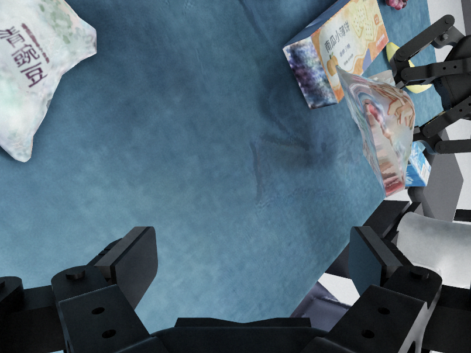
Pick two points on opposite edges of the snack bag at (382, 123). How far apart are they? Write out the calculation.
Real size ≈ 4.6 cm
Edges: (360, 131), (415, 113)
Size in the image = √((415 − 360)² + (131 − 113)²) = 58 px
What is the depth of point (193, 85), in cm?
35.9
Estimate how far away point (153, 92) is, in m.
0.328
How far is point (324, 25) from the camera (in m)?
0.440
